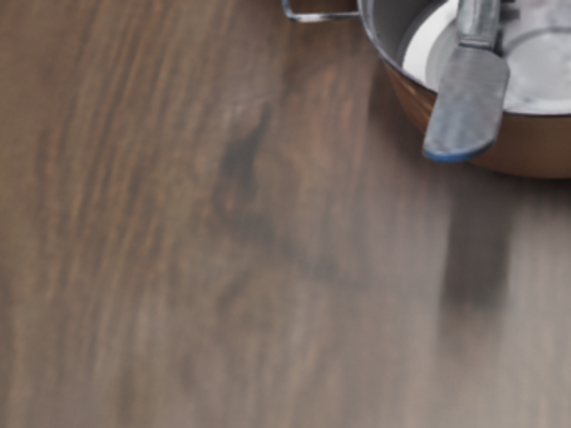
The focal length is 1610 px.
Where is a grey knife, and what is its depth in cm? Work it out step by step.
Pixel: (464, 104)
Opposite edges: (441, 72), (506, 89)
Apparent size = √((506 − 441)² + (89 − 72)²) = 67 px
Actual size ≈ 1.6 cm
Distance = focal length × actual size ÷ apparent size = 1610 × 1.6 ÷ 67 = 38.4 cm
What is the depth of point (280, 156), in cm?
41.4
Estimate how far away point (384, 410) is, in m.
0.355
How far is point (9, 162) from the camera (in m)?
0.422
